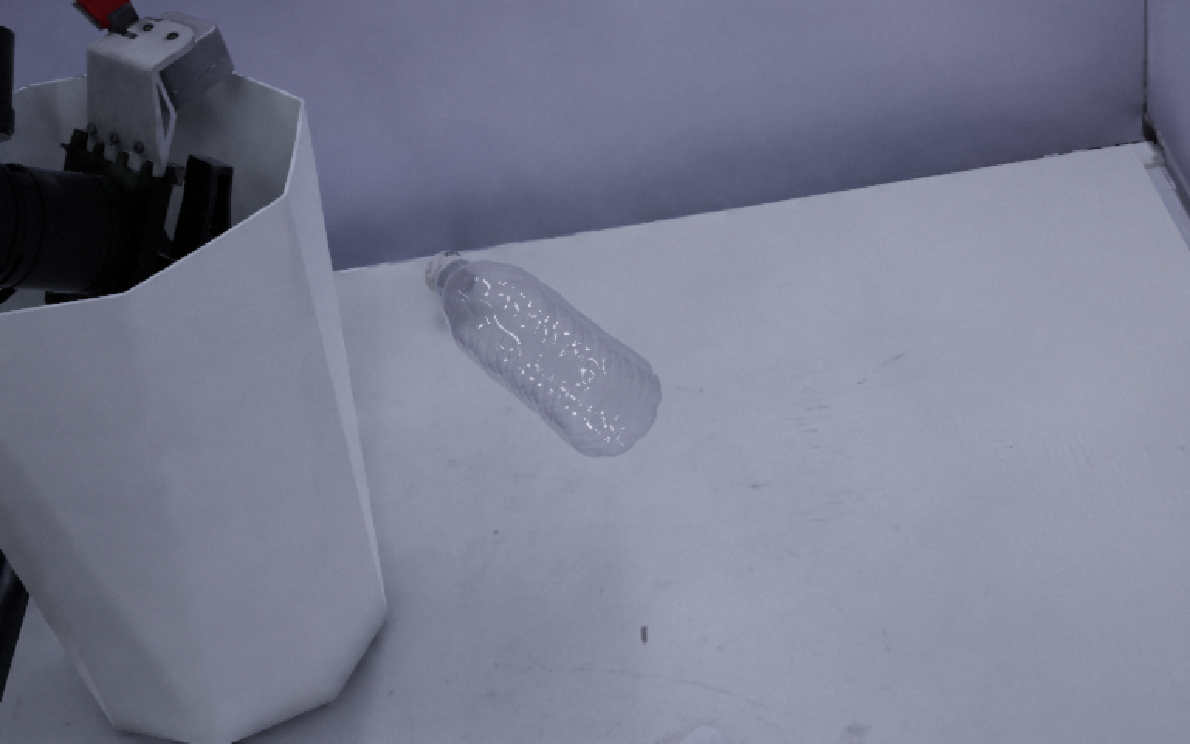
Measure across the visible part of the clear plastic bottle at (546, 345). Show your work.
Physical span ≈ 6.3 cm
Edge pixels: (508, 391), (576, 310)
Apparent span = √((576 - 508)² + (391 - 310)²) = 106 px
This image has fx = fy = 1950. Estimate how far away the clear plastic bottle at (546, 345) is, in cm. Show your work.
Depth = focal length × physical span / apparent span = 1950 × 6.3 / 106 = 115.9 cm
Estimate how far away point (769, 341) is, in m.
1.190
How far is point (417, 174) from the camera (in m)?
1.352
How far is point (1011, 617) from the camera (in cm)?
97.4
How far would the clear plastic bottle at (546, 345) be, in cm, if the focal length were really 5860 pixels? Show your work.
Depth = focal length × physical span / apparent span = 5860 × 6.3 / 106 = 348.3 cm
